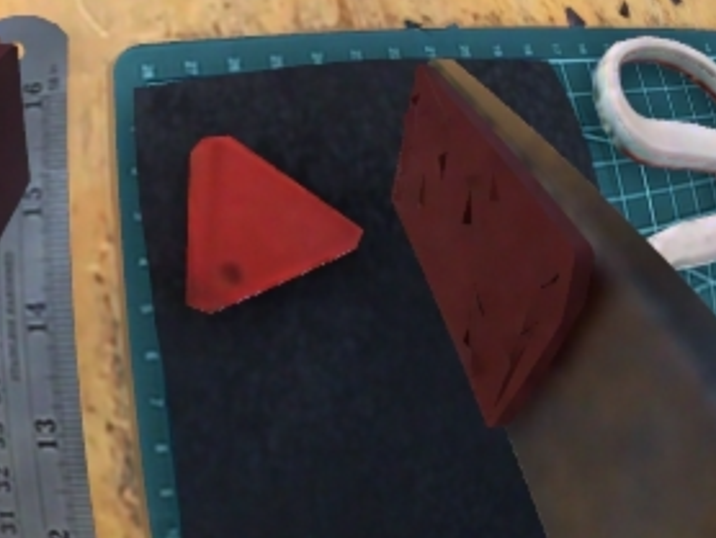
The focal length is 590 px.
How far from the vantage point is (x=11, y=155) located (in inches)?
2.54

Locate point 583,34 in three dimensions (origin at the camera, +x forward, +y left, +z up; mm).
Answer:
(158, -70, 65)

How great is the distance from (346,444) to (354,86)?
0.08 meters

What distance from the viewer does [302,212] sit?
119 millimetres

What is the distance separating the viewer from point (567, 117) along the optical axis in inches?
5.75

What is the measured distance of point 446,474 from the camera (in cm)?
12.7

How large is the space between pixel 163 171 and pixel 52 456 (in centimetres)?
6.7

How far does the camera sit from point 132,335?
4.62 inches

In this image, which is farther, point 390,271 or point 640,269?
point 390,271

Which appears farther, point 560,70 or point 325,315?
point 560,70

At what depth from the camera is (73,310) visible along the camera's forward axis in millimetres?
116

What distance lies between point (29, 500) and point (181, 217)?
72mm

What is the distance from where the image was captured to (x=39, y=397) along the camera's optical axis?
0.11m

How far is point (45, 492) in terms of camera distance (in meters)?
0.11

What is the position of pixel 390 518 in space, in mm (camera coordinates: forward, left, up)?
(123, -9, -55)

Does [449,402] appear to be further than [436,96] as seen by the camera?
Yes

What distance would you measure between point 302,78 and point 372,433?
80 mm
